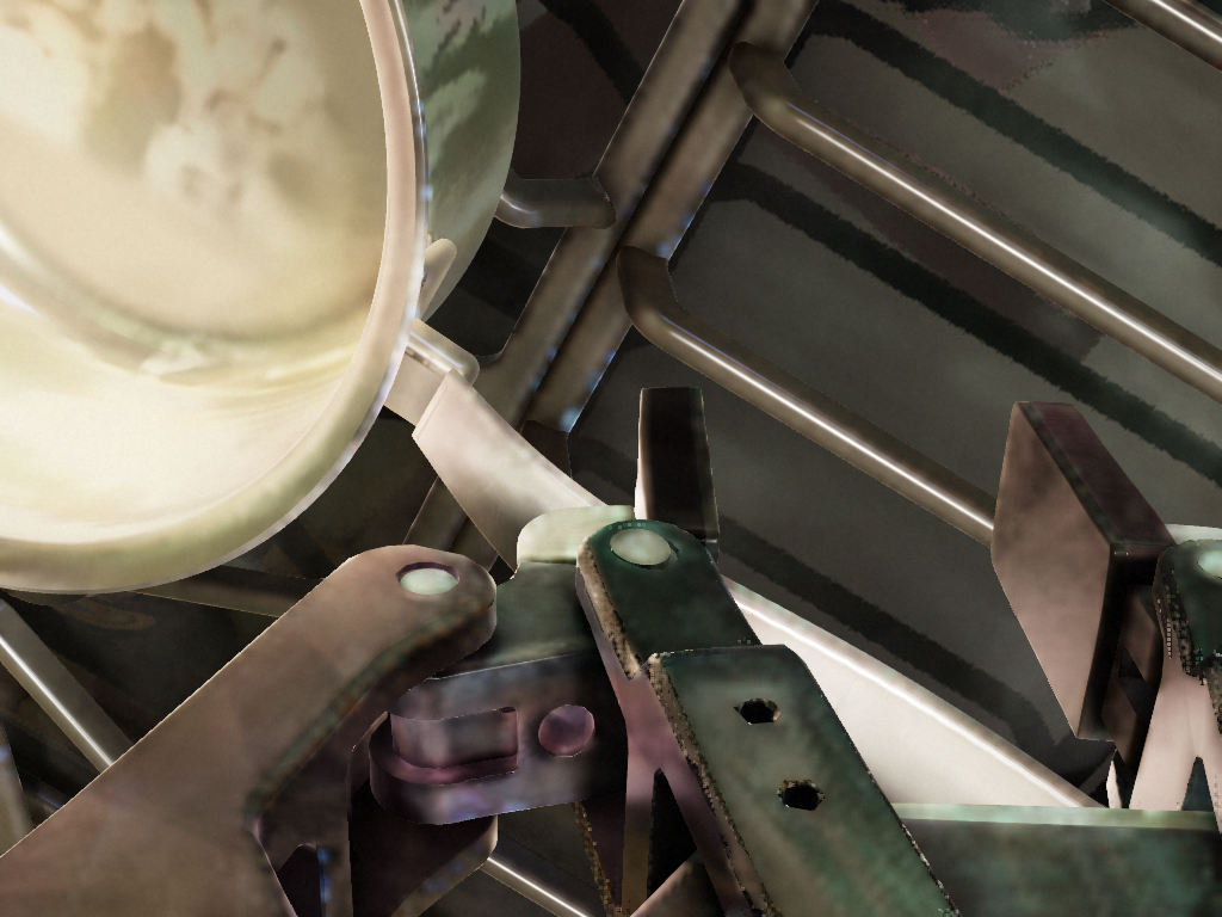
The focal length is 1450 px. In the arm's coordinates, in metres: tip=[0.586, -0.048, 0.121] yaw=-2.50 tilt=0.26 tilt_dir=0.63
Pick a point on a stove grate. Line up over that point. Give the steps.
Stove grate: pixel (708, 143)
Where the gripper would land: (936, 105)
Gap right in the picture ≈ -0.049 m
Gap up in the picture ≈ -0.005 m
Picture right, in the arm's axes = (cos(yaw), sin(yaw)) = (cos(-2.50), sin(-2.50)) = (-0.801, -0.598)
Picture up, in the arm's axes = (-sin(yaw), cos(yaw)) = (0.598, -0.801)
Move = gap right × picture right + gap up × picture up = -0.049 × (-0.801, -0.598) + (-0.005) × (0.598, -0.801) = (0.036, 0.033) m
Goal = tip + move = (0.586, -0.048) + (0.036, 0.033) = (0.622, -0.015) m
Distance to move = √(0.036² + 0.033²) = 0.049 m
Already lined up (within 0.02 m)? 0.049 ≥ 0.02, so no
